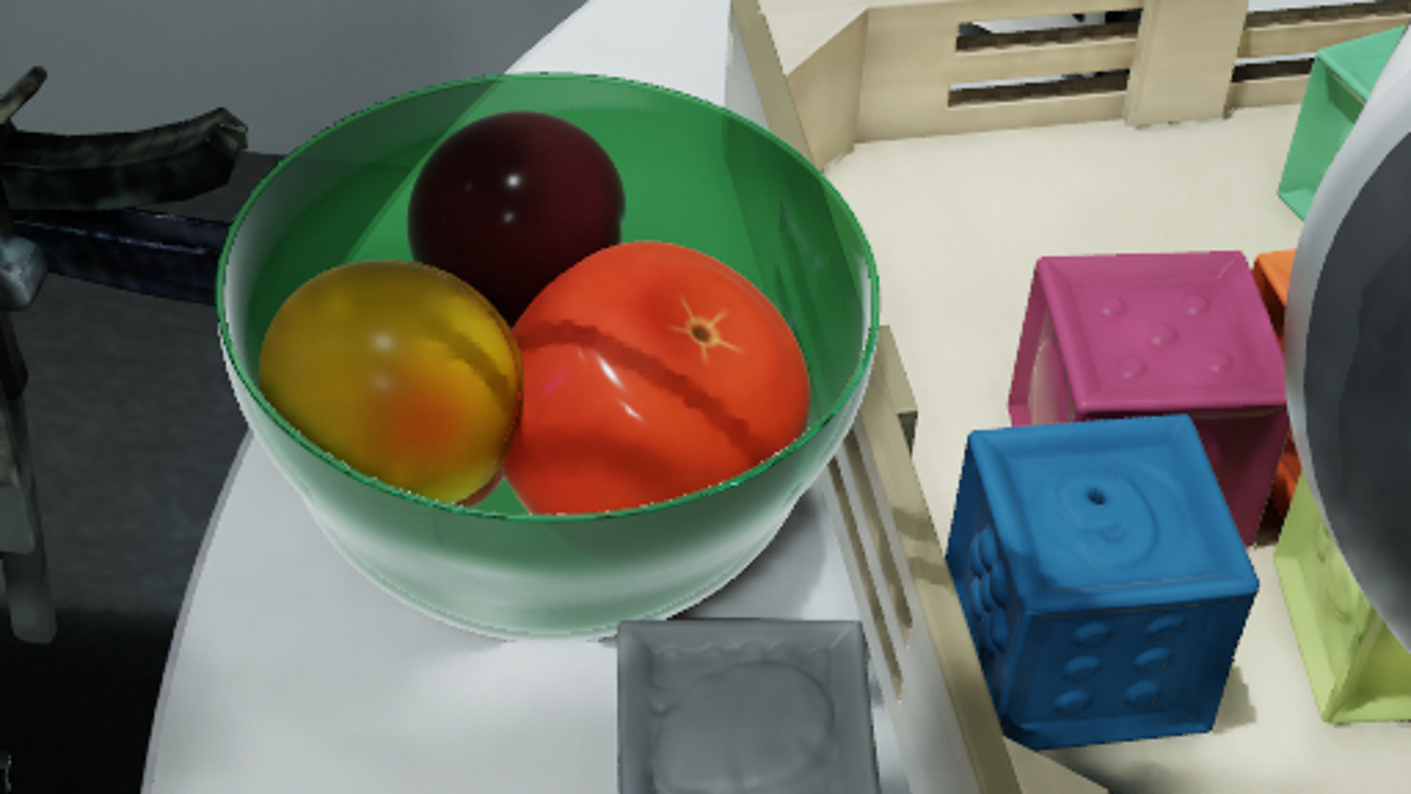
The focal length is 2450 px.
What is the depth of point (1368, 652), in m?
0.570
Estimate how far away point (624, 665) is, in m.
0.525
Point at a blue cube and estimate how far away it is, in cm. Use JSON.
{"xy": [1095, 591], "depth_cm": 54.0}
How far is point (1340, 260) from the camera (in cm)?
22.3
